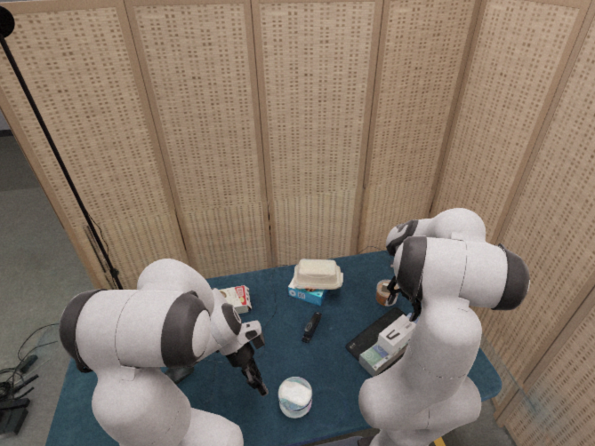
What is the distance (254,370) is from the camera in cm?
102.1

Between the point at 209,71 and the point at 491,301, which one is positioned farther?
the point at 209,71

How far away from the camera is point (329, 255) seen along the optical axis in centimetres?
218.9

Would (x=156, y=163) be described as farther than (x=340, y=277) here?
Yes

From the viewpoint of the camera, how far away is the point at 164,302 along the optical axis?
0.519 meters

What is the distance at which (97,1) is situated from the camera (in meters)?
1.314

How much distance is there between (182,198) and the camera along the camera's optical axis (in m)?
1.885

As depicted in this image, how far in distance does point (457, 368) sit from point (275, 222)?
150.7cm

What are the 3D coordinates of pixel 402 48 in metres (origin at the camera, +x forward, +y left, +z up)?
(1.530, -0.438, 0.730)

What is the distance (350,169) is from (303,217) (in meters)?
0.381

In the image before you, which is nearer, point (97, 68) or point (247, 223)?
point (97, 68)

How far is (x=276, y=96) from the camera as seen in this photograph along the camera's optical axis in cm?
160.4

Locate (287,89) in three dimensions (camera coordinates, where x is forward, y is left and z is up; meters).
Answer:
(1.586, 0.043, 0.581)

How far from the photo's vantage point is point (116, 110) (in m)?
1.537

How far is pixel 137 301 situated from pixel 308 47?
4.267 ft

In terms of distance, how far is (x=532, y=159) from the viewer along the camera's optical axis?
147.0 centimetres

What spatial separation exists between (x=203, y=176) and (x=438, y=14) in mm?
1261

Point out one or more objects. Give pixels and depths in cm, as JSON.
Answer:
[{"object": "blue box", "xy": [318, 296], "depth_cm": 138.9}, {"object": "beige lidded food container", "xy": [322, 268], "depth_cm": 141.1}, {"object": "white box", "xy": [387, 337], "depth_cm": 118.6}]
